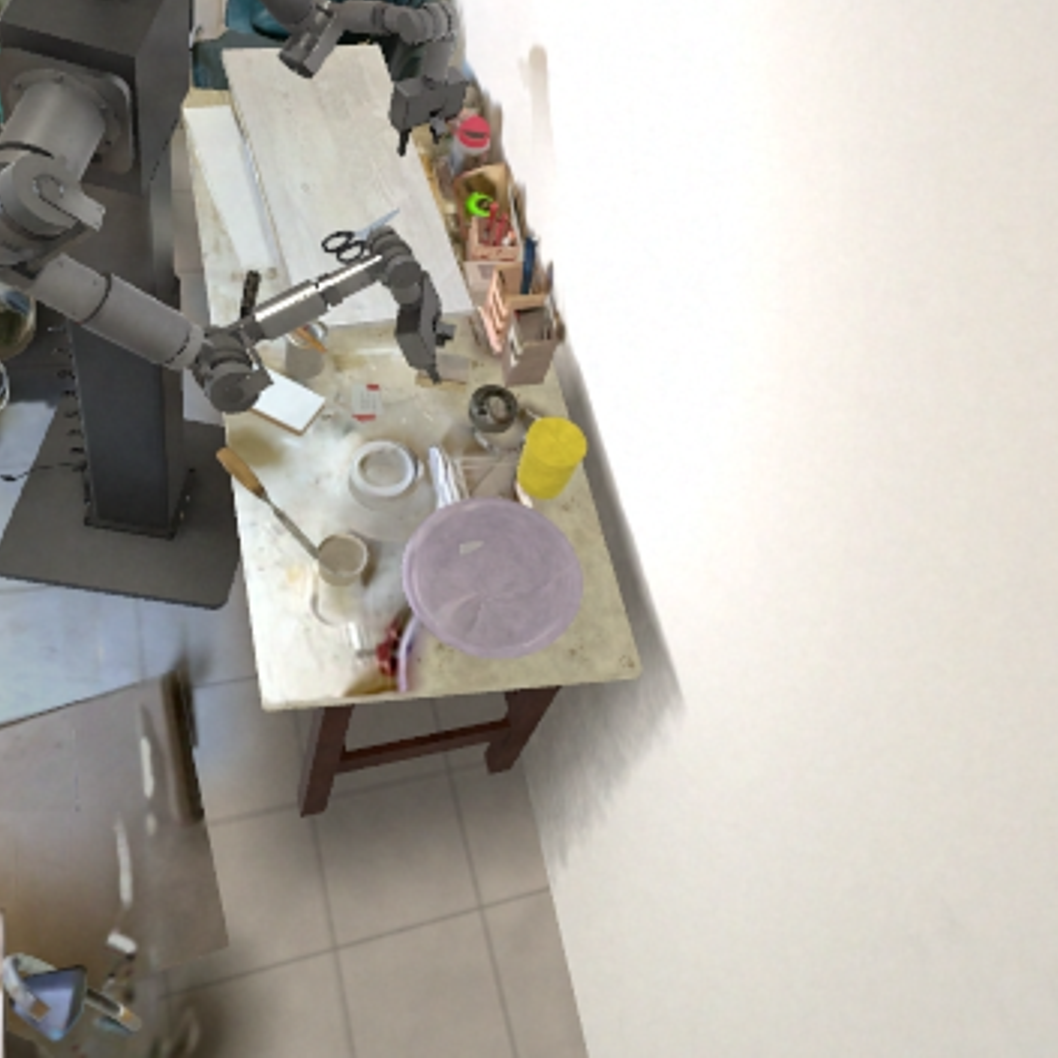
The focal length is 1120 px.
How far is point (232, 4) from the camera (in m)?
2.726
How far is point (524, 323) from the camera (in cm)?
213.0
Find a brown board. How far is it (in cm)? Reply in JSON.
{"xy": [28, 819], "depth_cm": 217.4}
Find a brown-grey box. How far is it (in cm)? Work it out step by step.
Location: (530, 353)
Edge pixels: (523, 307), (533, 384)
Size in pixels = √((533 - 523)² + (384 - 307)²) = 78 px
Real size ≈ 15.0 cm
Depth = focal length · real size / size in pixels = 1120 · 15.0 / 78 = 215.4 cm
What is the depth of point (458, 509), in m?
1.852
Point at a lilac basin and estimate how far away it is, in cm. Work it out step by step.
Location: (488, 617)
Edge pixels: (402, 577), (582, 577)
Size in pixels = 582 - 402 = 180 px
Real size ≈ 29.1 cm
Depth = focal length · real size / size in pixels = 1120 · 29.1 / 180 = 181.1 cm
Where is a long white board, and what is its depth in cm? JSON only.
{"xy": [238, 214], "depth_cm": 215.8}
